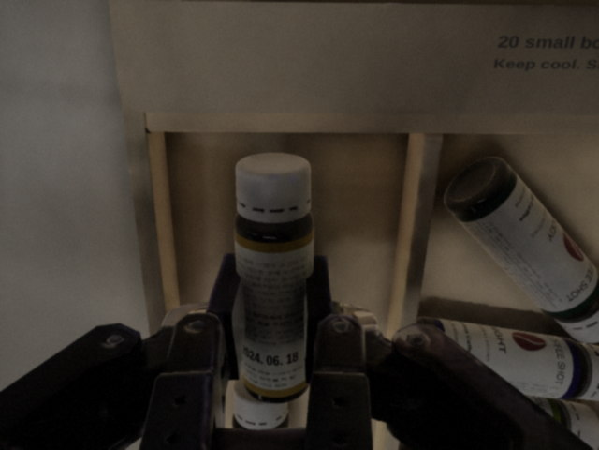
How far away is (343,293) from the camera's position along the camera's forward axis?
202mm

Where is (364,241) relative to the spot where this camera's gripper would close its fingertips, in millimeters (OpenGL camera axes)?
(32, 12, -18)

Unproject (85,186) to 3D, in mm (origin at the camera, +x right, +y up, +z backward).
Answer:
(-75, 14, -183)

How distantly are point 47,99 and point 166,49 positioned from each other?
5.8 cm

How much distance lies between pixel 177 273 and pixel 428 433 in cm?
10.9

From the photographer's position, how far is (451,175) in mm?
183

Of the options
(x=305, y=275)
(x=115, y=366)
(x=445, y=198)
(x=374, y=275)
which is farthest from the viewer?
(x=374, y=275)

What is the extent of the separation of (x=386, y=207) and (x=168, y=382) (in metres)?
0.11

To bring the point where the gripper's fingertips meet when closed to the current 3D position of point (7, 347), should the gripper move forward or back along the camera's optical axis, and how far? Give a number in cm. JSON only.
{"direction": "forward", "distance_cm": 3.7}

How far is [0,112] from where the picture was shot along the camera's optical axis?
6.77 inches

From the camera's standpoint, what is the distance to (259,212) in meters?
0.14

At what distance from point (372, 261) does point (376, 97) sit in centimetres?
7.2

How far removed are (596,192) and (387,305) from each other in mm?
86

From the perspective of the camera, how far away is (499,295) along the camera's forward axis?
0.20 m

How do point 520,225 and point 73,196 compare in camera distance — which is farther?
point 73,196

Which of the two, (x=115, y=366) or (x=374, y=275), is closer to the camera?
(x=115, y=366)

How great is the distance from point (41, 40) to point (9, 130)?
3.3 cm

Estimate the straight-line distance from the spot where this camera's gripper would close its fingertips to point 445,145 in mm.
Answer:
73

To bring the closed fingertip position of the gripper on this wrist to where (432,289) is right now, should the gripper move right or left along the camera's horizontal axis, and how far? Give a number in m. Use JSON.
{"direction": "right", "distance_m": 0.059}

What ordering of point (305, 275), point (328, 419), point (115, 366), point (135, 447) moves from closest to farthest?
1. point (328, 419)
2. point (115, 366)
3. point (305, 275)
4. point (135, 447)

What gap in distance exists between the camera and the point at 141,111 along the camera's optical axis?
0.14 meters

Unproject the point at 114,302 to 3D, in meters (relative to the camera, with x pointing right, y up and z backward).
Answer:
(-0.072, -0.030, -0.204)

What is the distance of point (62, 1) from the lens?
159mm

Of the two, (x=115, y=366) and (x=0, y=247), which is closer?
(x=115, y=366)

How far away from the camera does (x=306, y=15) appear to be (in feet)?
0.44

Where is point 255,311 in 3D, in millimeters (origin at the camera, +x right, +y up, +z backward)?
(-13, -26, -154)

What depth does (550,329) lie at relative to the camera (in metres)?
0.21
